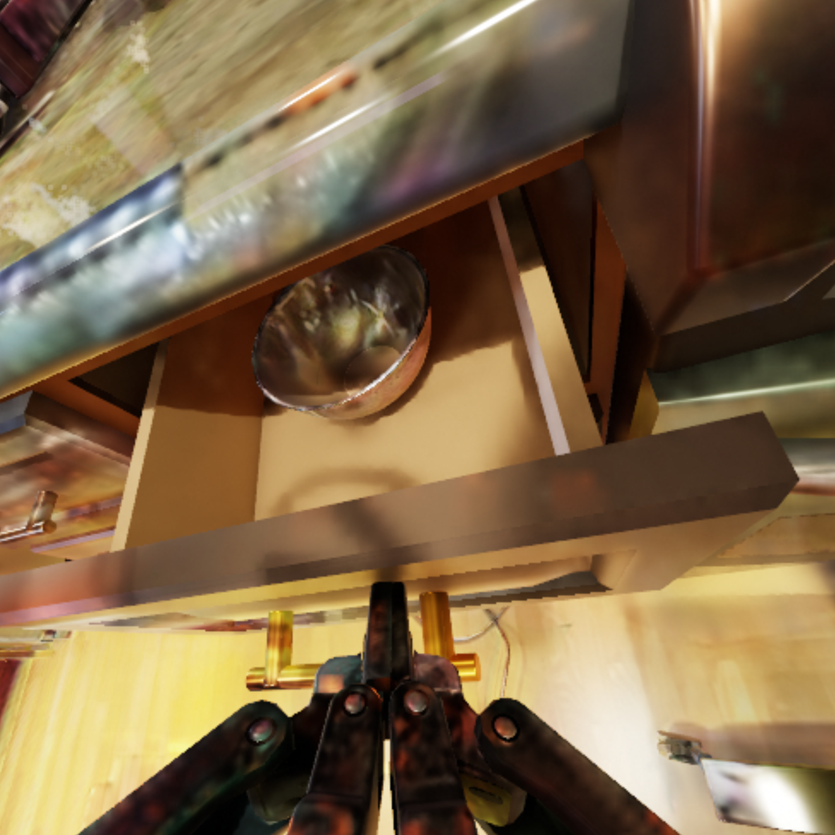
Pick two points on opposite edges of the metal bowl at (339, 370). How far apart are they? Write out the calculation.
Actual span ≈ 12.2 cm
Edges: (257, 380), (429, 306)
Span in pixels = sqrt((429 - 257)^2 + (380 - 306)^2) = 187 px
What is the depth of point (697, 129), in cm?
6.9
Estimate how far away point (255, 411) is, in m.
0.325
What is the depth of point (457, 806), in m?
0.067
